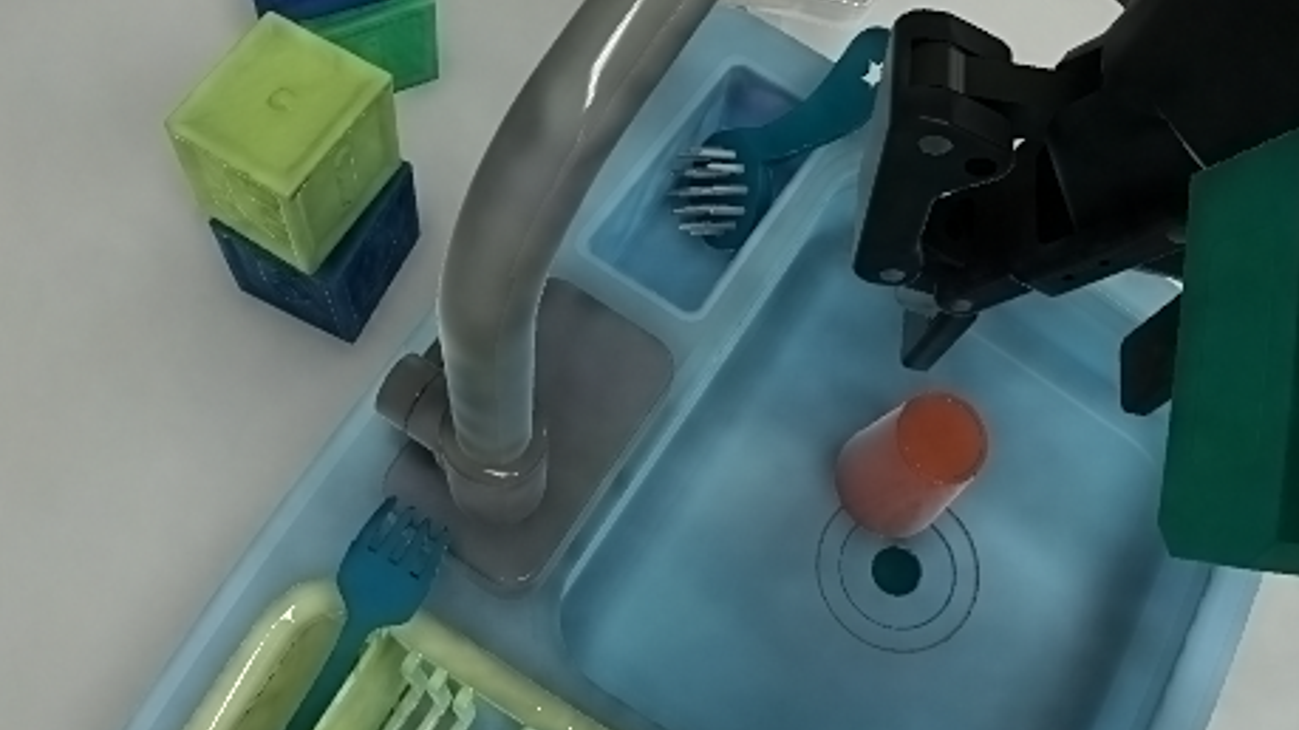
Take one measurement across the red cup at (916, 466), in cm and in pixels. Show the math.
Physical span ≈ 3.5 cm
Endpoints: (874, 424), (950, 500)
Span in pixels = √((950 - 874)² + (500 - 424)²) = 107 px
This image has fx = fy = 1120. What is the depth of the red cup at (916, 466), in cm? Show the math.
Depth = focal length × physical span / span in pixels = 1120 × 3.5 / 107 = 36.6 cm
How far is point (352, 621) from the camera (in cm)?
26.9
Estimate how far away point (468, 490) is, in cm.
25.3
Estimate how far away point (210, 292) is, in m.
0.389
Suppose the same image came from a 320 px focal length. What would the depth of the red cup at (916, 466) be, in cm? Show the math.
Depth = focal length × physical span / span in pixels = 320 × 3.5 / 107 = 10.5 cm
